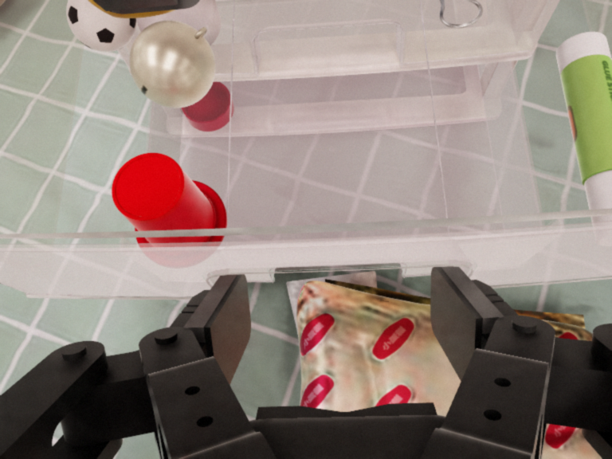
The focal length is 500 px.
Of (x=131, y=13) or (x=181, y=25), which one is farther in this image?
(x=181, y=25)

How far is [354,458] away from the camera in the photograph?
75 mm

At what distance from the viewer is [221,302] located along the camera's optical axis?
131mm

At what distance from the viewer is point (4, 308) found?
305 millimetres

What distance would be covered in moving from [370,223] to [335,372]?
0.131 metres

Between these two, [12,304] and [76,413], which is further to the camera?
[12,304]

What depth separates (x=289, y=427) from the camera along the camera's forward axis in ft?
0.271

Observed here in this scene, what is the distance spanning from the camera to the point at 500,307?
12.8cm

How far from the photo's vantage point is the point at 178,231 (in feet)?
0.373

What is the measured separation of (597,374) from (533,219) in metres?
0.034

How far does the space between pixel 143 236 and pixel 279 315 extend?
0.186 m

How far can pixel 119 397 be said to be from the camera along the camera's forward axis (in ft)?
0.350

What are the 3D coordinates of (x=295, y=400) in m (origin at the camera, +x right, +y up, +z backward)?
(-0.006, -0.094, -0.277)

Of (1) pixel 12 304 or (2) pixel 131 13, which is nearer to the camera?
(2) pixel 131 13

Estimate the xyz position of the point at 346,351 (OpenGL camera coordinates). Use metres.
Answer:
(0.018, -0.056, -0.228)

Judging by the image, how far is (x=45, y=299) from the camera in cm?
30.4

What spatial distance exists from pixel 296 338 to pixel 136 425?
18.1cm
